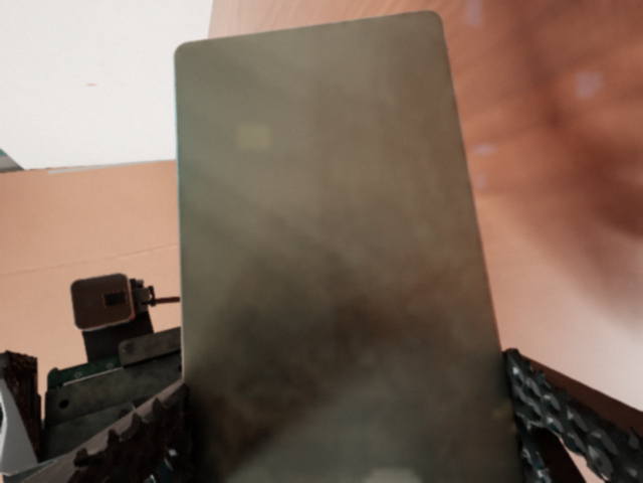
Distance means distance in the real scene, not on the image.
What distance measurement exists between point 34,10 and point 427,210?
1.775ft

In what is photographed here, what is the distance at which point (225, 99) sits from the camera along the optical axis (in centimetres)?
9.7

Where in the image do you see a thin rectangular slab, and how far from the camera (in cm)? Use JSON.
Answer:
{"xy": [347, 244], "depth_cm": 8.8}

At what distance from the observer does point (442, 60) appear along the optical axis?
0.310ft

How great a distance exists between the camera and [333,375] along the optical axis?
83mm

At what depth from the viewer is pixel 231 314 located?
0.087 m

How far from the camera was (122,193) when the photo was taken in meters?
0.856

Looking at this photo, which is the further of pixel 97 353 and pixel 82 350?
pixel 82 350

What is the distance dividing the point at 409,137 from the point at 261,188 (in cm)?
4.1

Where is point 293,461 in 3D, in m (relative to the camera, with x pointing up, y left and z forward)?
(-0.051, 0.006, 0.081)

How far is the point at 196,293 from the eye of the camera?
0.290 feet

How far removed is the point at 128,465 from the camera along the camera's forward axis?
0.061 m

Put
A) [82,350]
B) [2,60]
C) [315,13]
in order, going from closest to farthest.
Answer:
[315,13] < [2,60] < [82,350]

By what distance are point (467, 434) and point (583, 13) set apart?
0.403 ft

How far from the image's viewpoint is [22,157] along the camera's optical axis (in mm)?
732

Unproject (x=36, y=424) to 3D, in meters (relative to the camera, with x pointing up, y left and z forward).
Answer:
(-0.117, 0.183, 0.224)

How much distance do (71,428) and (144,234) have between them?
2.306ft

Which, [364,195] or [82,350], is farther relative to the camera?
[82,350]
